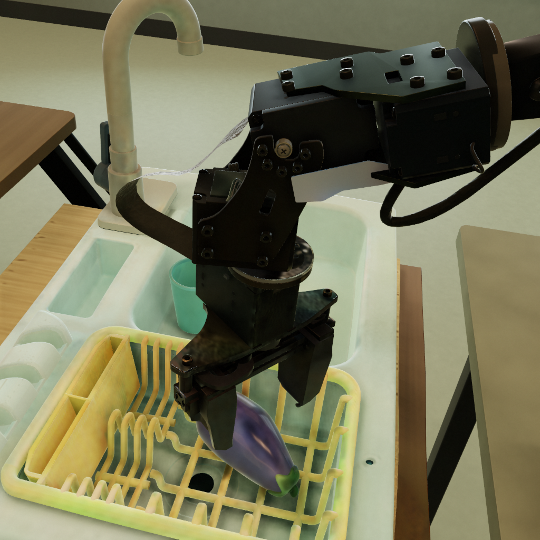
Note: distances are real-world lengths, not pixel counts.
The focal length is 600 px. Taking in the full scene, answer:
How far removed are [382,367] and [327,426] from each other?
0.192 feet

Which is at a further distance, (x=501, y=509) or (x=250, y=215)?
(x=501, y=509)

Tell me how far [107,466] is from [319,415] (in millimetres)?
139

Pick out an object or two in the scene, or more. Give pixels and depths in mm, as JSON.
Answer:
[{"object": "yellow dish rack", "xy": [91, 386], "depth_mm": 385}, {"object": "faucet spout", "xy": [119, 27], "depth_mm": 430}]

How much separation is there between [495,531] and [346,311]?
0.207 m

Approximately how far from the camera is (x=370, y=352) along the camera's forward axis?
41.8 cm

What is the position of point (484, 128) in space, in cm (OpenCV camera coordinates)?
(7.2, -4.7, 20.3)

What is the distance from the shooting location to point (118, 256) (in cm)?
50.9

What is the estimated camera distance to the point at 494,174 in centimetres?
25.3

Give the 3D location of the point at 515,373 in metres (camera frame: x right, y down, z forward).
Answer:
(0.227, 0.095, 0.556)

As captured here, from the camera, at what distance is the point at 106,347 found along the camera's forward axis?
1.314ft

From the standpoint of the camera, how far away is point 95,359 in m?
0.389

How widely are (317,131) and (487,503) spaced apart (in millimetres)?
369

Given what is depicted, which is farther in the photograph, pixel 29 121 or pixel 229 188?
pixel 29 121

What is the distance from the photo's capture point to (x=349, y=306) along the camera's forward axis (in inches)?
21.49

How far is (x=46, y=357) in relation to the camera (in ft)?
1.236

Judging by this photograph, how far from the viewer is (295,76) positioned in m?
0.235

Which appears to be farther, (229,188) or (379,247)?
(379,247)
